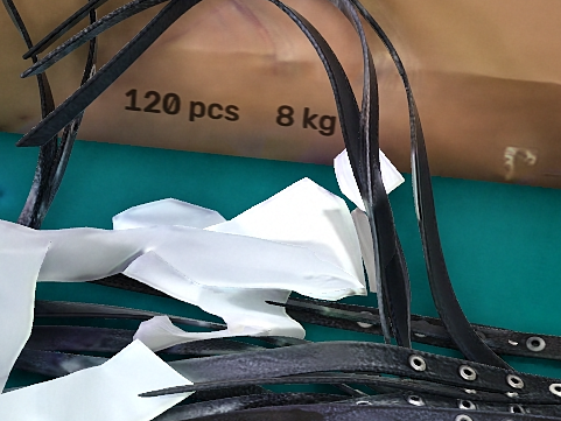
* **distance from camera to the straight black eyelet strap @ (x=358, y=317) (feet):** 5.1
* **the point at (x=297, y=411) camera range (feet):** 4.8
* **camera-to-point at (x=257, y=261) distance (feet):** 5.1
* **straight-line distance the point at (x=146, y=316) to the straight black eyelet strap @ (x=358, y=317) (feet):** 0.4
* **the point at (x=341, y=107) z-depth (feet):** 5.0
